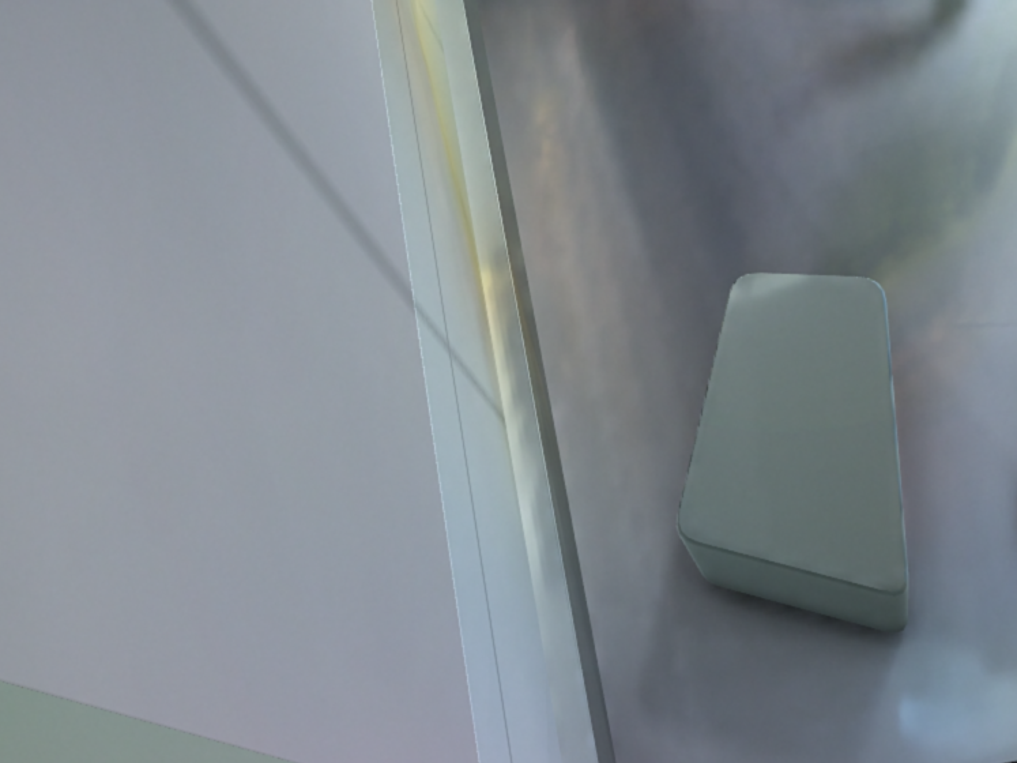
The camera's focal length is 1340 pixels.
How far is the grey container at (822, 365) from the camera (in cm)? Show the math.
Actual size: about 13.2 cm
Edge pixels: (792, 274), (792, 606)
Size in the image = 606 - 274 = 332 px
Depth = focal length * actual size / size in the image = 1340 * 13.2 / 332 = 53.3 cm
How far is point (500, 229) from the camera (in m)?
0.61
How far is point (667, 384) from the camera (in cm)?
60.3
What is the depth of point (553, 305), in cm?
63.1
